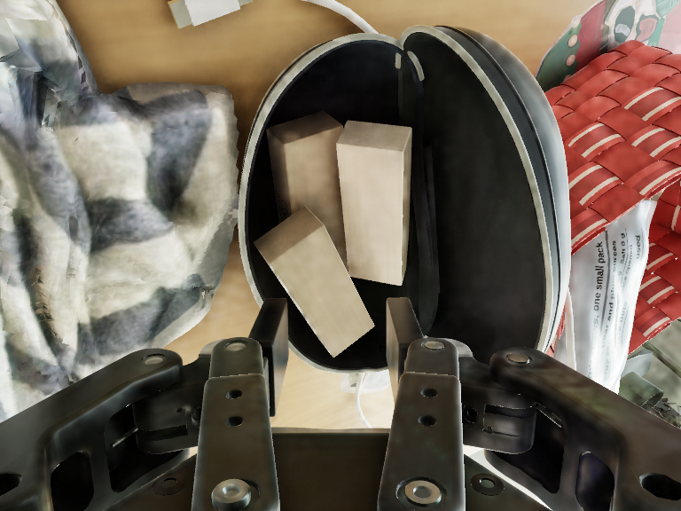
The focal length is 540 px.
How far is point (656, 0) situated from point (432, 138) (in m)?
0.158

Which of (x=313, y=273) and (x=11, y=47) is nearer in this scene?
(x=11, y=47)

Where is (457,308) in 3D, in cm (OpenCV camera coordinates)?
(5.8, 2.6, 26.6)

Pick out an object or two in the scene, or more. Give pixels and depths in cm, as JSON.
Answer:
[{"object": "wooden block", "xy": [307, 283], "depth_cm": 21.1}]

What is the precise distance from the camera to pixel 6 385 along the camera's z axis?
0.196 m

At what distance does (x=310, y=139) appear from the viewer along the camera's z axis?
192mm

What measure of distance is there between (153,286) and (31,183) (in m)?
0.065

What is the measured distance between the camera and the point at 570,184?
214 millimetres

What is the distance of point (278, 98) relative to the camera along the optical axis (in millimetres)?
171

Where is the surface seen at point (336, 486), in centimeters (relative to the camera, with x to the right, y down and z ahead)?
(-0.1, 3.6, 8.4)

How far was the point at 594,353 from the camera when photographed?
0.241 metres

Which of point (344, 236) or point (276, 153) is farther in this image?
point (344, 236)

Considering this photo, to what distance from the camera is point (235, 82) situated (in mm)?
189

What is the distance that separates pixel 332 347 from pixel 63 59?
0.154m

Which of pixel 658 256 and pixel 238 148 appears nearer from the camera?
pixel 238 148

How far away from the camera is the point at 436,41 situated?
0.590 feet

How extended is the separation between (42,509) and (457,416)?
0.067 metres

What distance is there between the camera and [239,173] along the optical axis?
0.211 m
